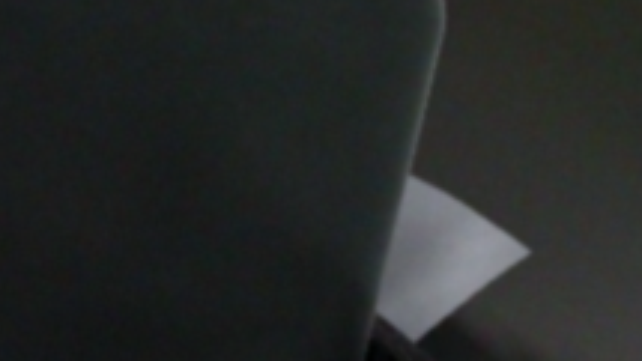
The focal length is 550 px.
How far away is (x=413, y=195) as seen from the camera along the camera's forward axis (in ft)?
0.341

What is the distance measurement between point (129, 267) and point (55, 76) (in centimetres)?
2.6

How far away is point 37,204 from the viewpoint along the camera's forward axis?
0.061 m

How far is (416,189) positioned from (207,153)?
0.050 meters

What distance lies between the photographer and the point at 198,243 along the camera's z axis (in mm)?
68

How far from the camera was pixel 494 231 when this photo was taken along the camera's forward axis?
0.360 ft

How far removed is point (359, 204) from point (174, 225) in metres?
0.022

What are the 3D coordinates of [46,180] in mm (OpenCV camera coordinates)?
(-32, 0, 59)

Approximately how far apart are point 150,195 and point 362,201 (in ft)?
0.082

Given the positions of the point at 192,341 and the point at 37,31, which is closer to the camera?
the point at 37,31

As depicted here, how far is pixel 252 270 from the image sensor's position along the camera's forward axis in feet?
0.233

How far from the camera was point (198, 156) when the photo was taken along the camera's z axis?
0.204 feet

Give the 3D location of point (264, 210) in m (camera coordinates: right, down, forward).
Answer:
(-0.007, 0.003, 0.067)

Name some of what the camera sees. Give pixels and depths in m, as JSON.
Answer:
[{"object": "dark green rectangular case", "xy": [94, 267], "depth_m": 0.066}]

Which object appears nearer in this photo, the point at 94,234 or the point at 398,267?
the point at 94,234

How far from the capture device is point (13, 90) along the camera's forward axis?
5.4 centimetres

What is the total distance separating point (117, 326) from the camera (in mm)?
71

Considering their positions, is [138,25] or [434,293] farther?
[434,293]
